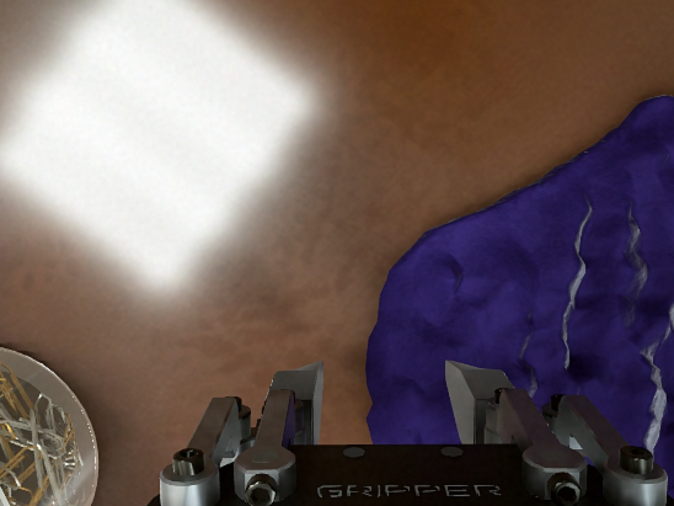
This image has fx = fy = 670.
> Let me know the depth of pixel 292,357. Answer in millimetres.
252
> Depth estimate for pixel 618,224, please. Answer in millimetres.
235
> Pixel 292,357 and pixel 597,5: distance (millimetres)?
168
> Could you check if pixel 643,257 is closer to the camera than 600 millimeters?
yes
> Tell me the distance from the camera to pixel 606,204. Answer in millimetres.
235
